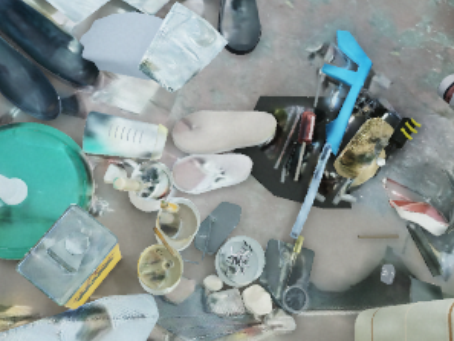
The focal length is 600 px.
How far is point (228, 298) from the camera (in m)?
1.092
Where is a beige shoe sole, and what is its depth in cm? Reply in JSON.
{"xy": [234, 130], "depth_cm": 115.7}
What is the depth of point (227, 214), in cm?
114.7
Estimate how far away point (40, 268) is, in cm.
87.8
